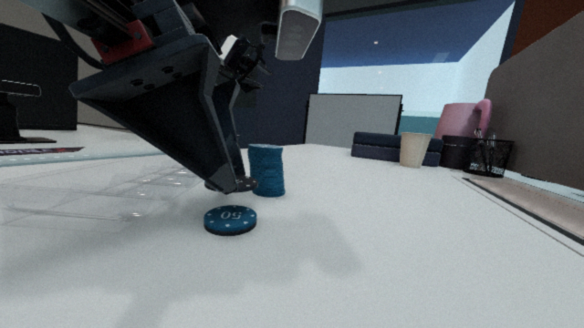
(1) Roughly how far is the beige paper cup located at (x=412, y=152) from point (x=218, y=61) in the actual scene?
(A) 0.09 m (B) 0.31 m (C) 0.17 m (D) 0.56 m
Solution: D
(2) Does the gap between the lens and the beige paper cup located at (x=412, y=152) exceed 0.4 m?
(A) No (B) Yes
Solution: B
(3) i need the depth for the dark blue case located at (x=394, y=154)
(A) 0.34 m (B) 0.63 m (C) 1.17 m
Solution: B
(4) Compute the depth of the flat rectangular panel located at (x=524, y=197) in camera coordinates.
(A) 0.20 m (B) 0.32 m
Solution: B
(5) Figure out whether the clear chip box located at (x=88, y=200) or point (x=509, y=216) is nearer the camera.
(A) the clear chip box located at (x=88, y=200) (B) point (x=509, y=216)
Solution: A
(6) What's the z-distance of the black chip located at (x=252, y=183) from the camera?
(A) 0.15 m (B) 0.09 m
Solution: A
